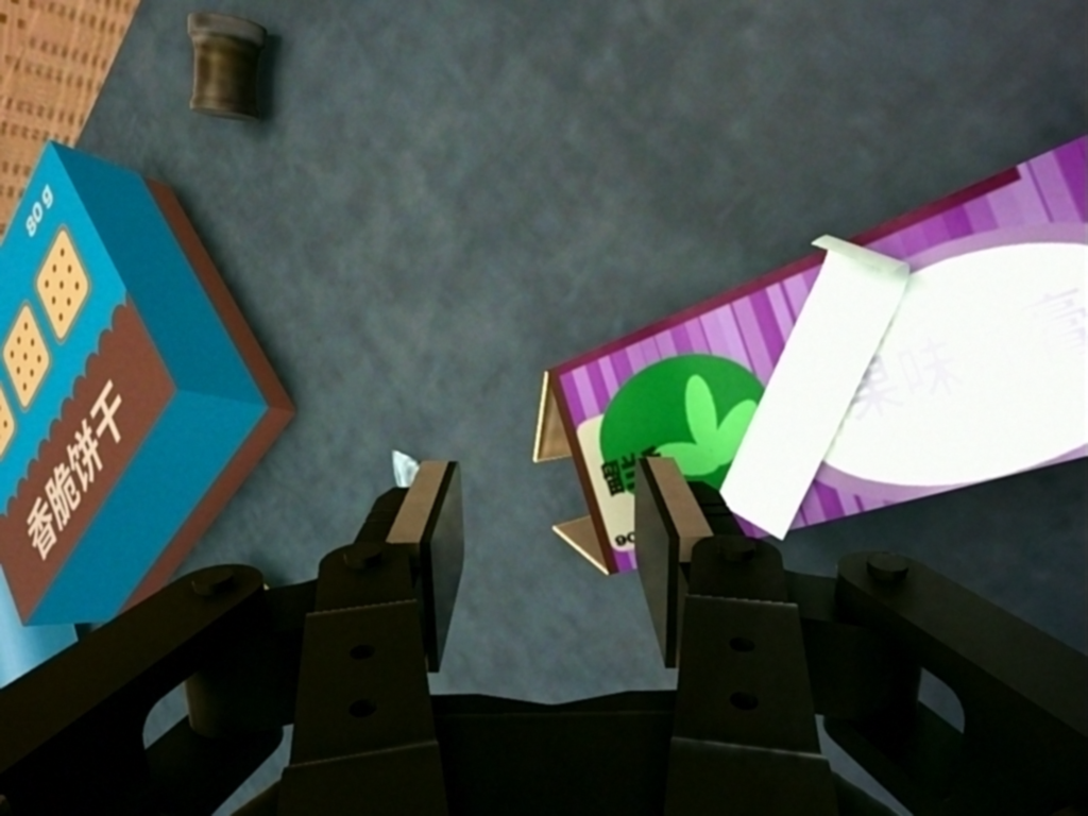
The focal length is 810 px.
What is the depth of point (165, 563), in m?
0.37
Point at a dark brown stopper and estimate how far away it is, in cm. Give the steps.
Location: (238, 52)
Opposite edges: (219, 117), (228, 14)
Apparent size = sqrt((228 - 219)^2 + (117 - 14)^2) = 103 px
Actual size ≈ 4.0 cm
Depth = focal length * actual size / apparent size = 810 * 4.0 / 103 = 31.5 cm
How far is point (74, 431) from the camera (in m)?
0.33
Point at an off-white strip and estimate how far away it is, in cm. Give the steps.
Location: (856, 308)
Opposite edges: (761, 528), (864, 248)
Apparent size = sqrt((864 - 761)^2 + (528 - 248)^2) = 298 px
Actual size ≈ 6.5 cm
Depth = focal length * actual size / apparent size = 810 * 6.5 / 298 = 17.7 cm
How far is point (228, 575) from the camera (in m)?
0.10
